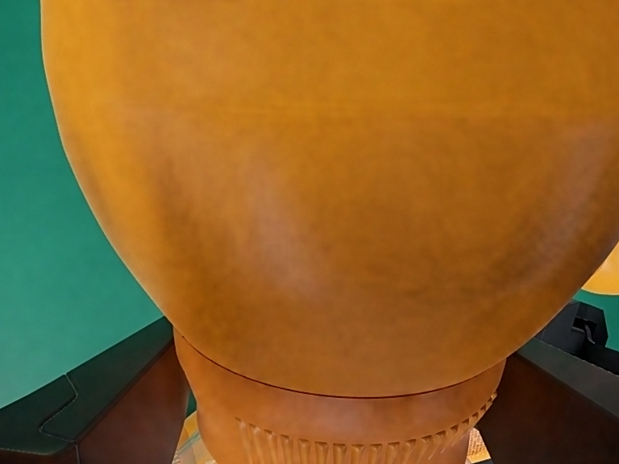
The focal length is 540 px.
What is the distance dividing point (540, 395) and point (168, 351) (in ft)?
0.186

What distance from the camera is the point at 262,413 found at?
7.2cm

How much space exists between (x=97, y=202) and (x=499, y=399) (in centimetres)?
7.2

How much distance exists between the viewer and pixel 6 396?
0.300 meters

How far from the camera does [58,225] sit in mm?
298

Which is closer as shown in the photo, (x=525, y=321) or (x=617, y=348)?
(x=525, y=321)

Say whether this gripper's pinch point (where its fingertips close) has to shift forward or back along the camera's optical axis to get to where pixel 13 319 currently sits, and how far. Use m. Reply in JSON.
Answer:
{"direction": "forward", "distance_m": 0.184}

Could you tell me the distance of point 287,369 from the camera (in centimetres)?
6.3

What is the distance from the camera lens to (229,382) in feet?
0.240

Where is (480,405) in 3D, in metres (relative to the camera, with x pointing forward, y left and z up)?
(0.079, -0.024, -0.025)

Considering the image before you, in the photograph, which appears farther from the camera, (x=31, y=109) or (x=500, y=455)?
(x=31, y=109)

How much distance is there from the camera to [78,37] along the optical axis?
5.3cm

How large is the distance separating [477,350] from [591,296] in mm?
504

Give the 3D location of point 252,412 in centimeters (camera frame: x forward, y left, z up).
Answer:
(7.3, 0.8, -2.4)

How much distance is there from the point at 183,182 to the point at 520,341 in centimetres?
4.5

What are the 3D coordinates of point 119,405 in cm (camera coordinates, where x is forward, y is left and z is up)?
(6.7, 2.4, -2.2)

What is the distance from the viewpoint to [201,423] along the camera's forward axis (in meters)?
0.091

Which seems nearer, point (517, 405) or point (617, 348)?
point (517, 405)

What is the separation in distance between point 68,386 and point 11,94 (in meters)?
0.261

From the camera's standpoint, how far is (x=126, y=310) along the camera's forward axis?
0.322m

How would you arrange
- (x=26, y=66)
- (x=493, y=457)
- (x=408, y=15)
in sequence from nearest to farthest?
(x=408, y=15)
(x=493, y=457)
(x=26, y=66)

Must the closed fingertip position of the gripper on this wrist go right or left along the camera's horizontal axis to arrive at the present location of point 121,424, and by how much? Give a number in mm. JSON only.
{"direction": "left", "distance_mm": 25}

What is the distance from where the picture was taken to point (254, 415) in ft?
0.238

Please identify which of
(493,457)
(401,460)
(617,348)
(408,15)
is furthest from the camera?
(617,348)

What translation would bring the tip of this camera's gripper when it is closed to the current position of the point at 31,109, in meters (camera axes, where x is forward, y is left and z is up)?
(0.172, 0.151, 0.088)

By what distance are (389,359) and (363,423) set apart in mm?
13

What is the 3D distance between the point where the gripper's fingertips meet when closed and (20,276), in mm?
244
